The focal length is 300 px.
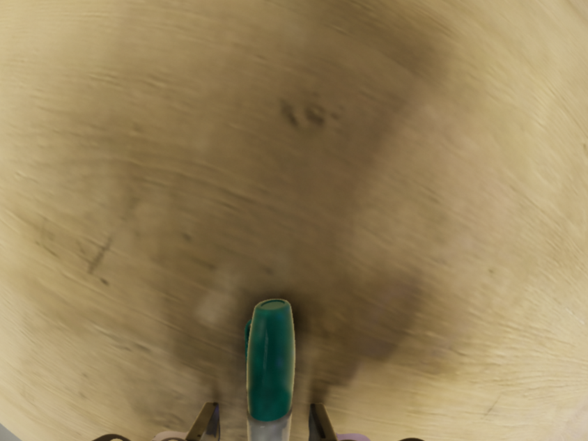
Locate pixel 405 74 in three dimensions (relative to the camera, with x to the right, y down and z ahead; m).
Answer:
(0.048, -0.062, 0.112)

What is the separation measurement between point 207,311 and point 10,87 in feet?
0.531

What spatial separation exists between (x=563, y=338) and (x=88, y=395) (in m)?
0.304

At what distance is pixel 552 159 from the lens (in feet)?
0.400

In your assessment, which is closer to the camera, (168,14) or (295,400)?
(168,14)

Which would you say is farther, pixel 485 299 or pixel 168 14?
pixel 485 299

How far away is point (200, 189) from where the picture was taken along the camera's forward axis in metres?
0.111

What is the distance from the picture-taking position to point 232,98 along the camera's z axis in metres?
0.108

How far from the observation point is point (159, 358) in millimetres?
117

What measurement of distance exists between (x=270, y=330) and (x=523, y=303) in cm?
14.1

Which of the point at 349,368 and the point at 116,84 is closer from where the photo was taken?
the point at 116,84

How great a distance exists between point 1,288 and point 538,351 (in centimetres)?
33.1

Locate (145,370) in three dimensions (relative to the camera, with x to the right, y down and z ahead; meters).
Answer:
(-0.070, 0.072, 0.117)

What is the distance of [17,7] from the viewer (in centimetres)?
8.9

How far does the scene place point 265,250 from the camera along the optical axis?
0.378 ft

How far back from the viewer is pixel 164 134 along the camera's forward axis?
10.8cm

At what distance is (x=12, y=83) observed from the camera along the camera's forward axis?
0.096 meters

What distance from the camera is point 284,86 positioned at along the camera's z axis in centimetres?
10.9

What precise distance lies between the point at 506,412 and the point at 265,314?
0.192 metres

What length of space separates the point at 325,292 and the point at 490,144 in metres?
0.104

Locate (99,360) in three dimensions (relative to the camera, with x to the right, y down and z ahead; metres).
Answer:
(-0.097, 0.070, 0.115)
